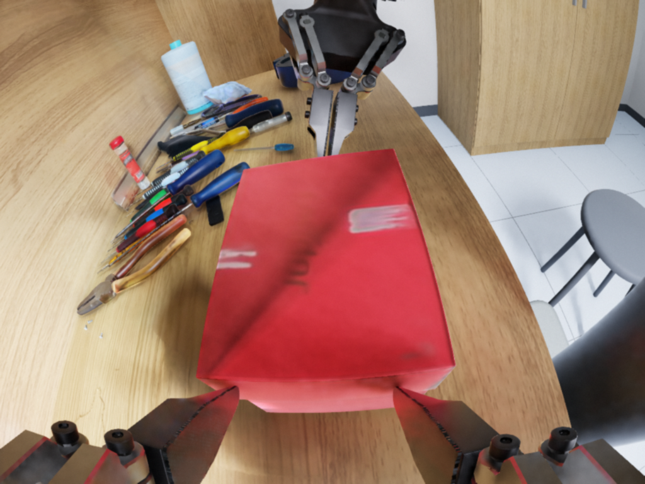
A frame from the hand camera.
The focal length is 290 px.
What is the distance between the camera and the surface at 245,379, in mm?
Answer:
around 95 millimeters
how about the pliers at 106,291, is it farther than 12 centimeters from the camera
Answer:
yes
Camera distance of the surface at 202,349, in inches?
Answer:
around 4.1 inches
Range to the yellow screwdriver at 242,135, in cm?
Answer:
around 40.4 centimeters
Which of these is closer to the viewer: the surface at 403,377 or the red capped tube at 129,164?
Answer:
the surface at 403,377
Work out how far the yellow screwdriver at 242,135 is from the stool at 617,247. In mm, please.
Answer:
around 837 millimeters
